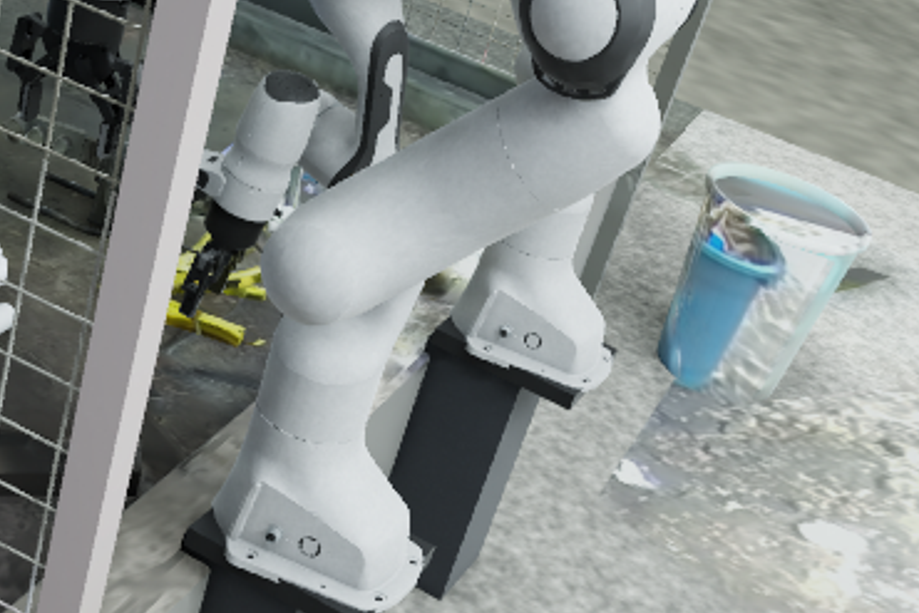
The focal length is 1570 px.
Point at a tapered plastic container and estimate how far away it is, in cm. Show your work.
Location: (741, 323)
Edges: (724, 399), (798, 178)
Size in the image = sqrt((798 - 724)^2 + (399 - 178)^2) = 233 px
Actual size: about 45.1 cm
Depth = focal length * actual size / size in the image = 1570 * 45.1 / 233 = 303.9 cm
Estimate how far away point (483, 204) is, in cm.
131.4
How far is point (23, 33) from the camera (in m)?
1.522
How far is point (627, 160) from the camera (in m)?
1.269
